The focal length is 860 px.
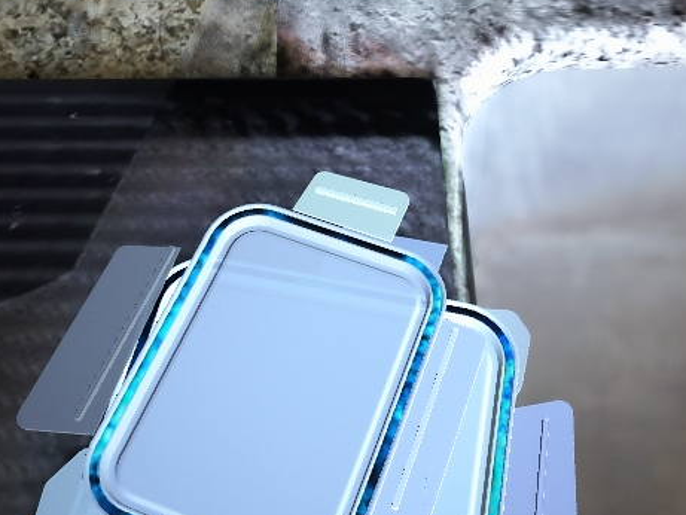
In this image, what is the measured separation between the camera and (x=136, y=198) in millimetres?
486

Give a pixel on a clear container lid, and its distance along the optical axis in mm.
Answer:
(337, 408), 408 mm

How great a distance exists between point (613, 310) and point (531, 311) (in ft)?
0.23

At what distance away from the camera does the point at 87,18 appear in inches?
22.82

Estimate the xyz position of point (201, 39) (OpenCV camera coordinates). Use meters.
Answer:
(-0.093, -0.144, 0.568)

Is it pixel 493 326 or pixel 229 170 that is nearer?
pixel 493 326

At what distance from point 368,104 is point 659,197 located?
0.31 metres

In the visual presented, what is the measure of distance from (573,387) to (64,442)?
422 millimetres

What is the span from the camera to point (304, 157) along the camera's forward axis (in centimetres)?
50.1

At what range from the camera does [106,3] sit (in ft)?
1.92

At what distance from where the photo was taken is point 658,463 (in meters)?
0.66

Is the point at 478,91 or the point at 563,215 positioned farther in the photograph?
the point at 563,215

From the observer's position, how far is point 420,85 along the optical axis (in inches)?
20.80

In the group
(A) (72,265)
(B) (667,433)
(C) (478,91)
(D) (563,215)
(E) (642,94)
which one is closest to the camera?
(A) (72,265)

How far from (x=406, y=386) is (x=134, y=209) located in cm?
18.7

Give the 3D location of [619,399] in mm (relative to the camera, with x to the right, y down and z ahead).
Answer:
(224, 115, 685)

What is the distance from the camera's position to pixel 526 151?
2.133 feet

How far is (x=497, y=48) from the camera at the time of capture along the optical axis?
0.56 m
